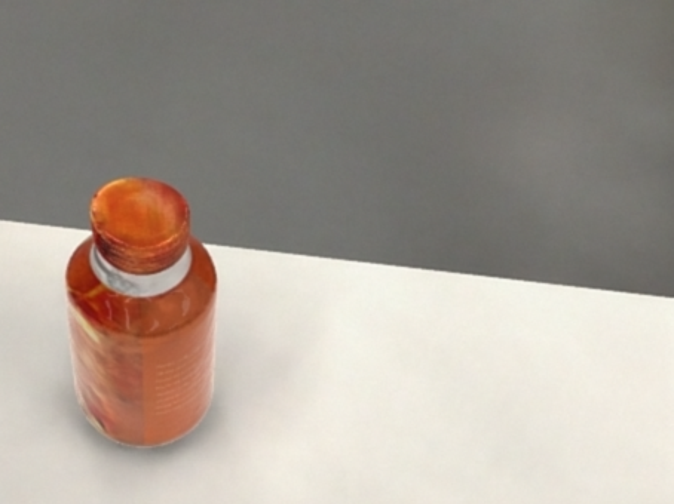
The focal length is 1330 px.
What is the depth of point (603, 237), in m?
1.810
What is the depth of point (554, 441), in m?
0.628
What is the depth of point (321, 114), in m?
1.920
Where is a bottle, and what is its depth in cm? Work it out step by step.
Pixel: (156, 393)
Endpoints: (70, 340), (215, 340)
Span in the image = 215 - 70 = 145 px
Physical span: about 6.2 cm
Distance from the camera = focal length * physical span / span in the image = 1330 * 6.2 / 145 = 56.9 cm
